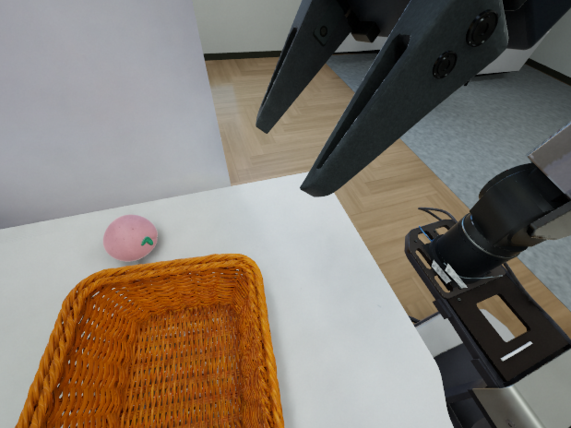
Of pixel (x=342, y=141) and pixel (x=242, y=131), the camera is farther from pixel (x=242, y=131).
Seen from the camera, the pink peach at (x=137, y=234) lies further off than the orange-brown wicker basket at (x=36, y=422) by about 15.6 cm.
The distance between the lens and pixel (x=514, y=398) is 23.9 cm.
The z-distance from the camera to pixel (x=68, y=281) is 32.3 cm.
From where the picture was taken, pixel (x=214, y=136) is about 41.2 cm away.
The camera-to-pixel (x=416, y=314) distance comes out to 102.3 cm.
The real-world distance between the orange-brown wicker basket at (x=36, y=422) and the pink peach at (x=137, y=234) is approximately 20.3 cm.
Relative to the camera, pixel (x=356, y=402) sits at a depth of 24.0 cm.
